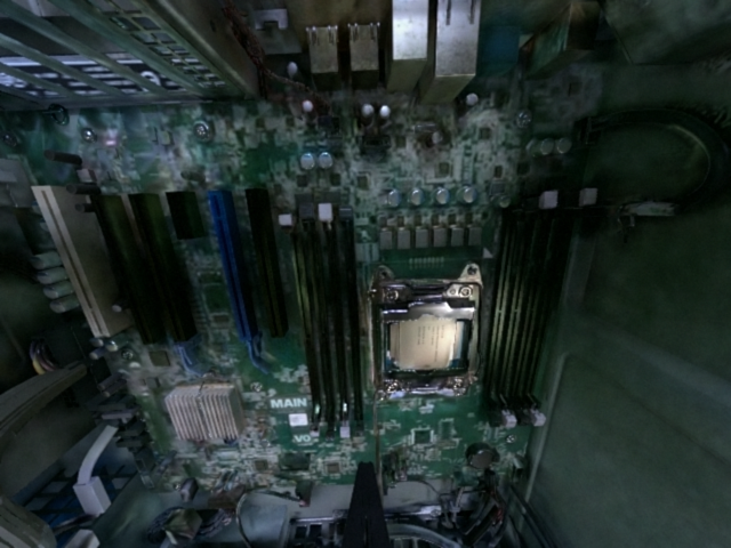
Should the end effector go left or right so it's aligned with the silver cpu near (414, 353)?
right
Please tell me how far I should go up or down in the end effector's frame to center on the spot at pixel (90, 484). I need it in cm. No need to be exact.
down 6 cm
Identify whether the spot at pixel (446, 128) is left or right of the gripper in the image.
right
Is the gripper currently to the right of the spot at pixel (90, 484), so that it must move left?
yes
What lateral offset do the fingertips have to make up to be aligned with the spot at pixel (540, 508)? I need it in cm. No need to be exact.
right 14 cm
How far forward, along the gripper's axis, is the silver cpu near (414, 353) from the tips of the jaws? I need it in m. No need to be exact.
0.06 m
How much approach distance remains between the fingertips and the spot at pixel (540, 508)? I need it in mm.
68 mm
